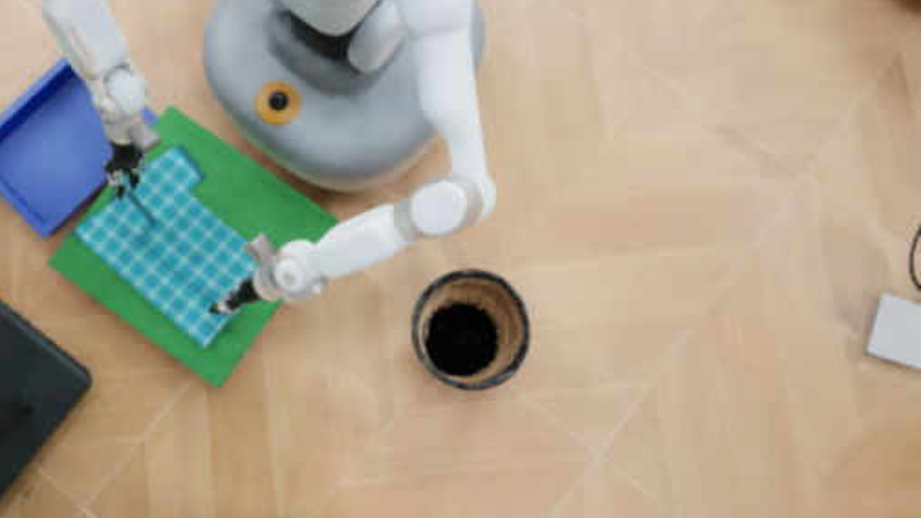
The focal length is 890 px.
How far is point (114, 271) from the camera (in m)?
1.968
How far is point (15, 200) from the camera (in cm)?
203.8
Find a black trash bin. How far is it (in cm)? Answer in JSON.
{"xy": [455, 330], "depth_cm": 198.9}
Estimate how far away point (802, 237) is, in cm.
201.4
